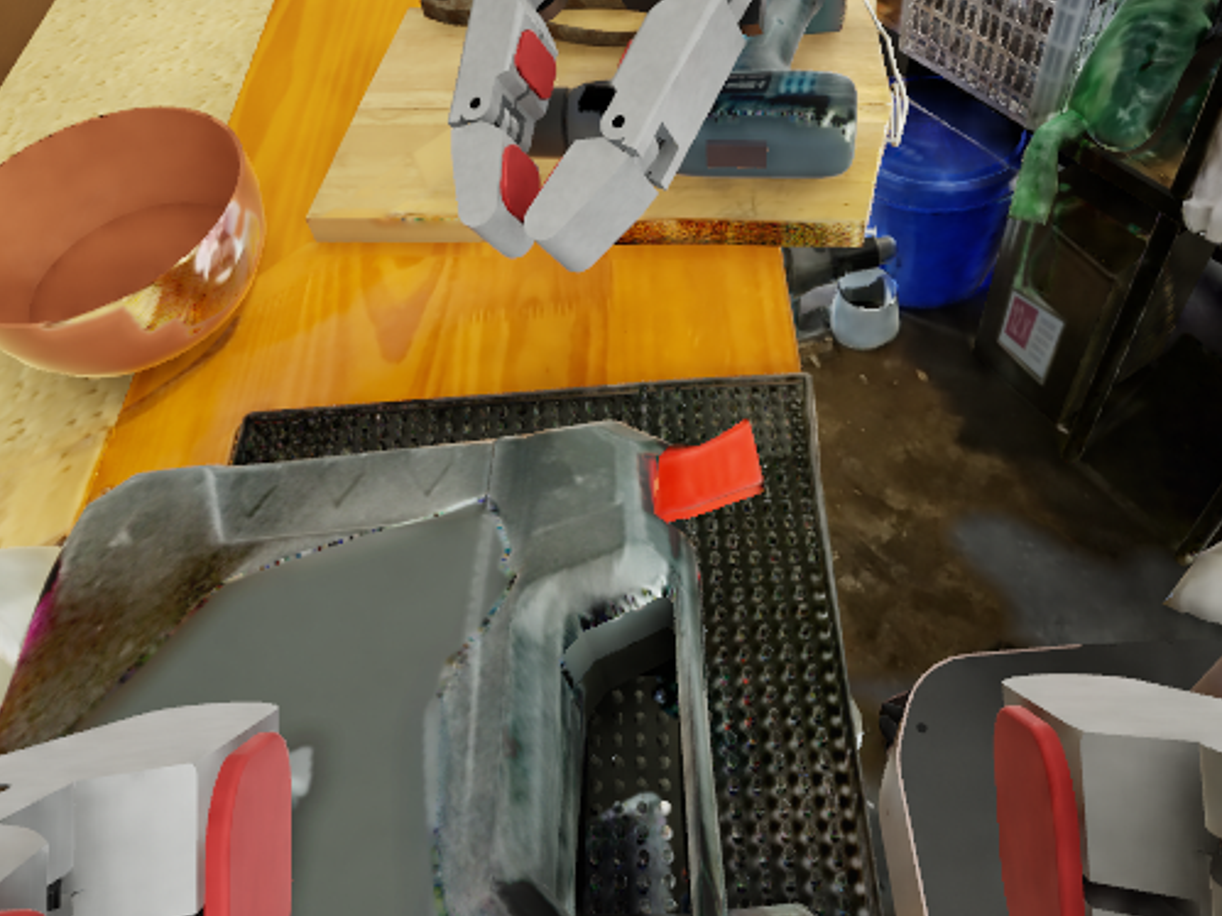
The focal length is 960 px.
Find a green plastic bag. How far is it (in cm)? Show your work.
Position in the image: (1110, 101)
Edge pixels: (1077, 74), (1155, 127)
Size in the image = sqrt((1155 - 1077)^2 + (127 - 74)^2) = 94 px
Actual size ≈ 12.1 cm
Depth = focal length * actual size / size in the image = 960 * 12.1 / 94 = 123.6 cm
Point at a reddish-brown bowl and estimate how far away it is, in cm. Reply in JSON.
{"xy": [162, 243], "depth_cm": 61.7}
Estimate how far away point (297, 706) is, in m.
0.307
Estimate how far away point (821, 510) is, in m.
0.448
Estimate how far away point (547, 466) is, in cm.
36.4
